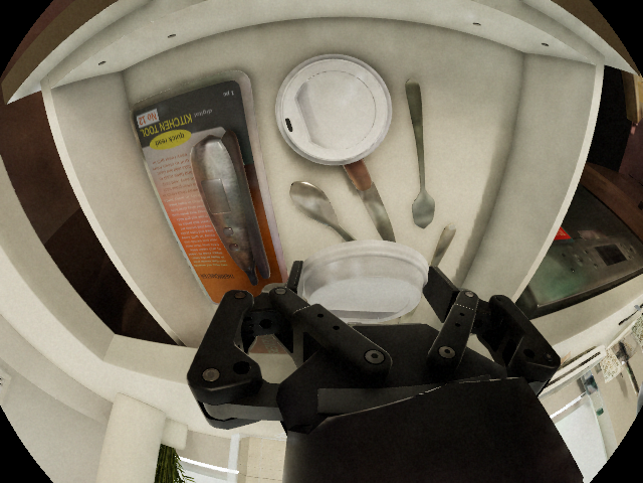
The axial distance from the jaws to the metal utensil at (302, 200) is 7 centimetres.
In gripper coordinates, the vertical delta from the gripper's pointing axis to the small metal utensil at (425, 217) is 2 centimetres up.
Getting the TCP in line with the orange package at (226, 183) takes 11 centimetres to the left and 6 centimetres up.
